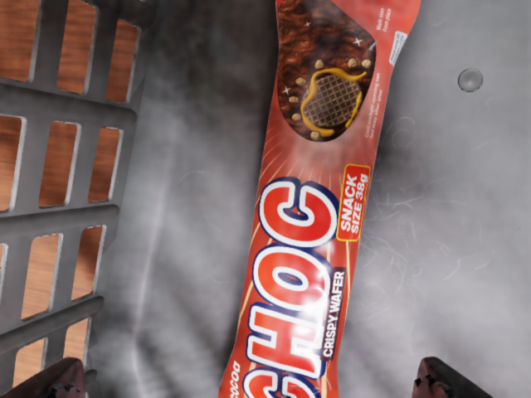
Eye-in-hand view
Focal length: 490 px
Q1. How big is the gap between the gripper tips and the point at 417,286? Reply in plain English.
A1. About 10.3 cm from the point at 417,286.

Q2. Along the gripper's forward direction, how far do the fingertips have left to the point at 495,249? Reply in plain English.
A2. Something like 8.0 cm.

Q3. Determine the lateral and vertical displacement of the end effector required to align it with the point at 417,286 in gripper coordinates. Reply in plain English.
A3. The gripper should go 5.6 cm right and 2.8 cm down.

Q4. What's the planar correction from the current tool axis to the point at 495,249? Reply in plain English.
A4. It's 8.1 cm right and 1.3 cm down.

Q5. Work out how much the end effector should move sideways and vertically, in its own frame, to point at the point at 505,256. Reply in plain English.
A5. The alignment correction needed for the point at 505,256 in the tool frame is 8.4 cm right and 1.4 cm down.

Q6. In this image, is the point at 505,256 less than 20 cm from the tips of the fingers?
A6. yes

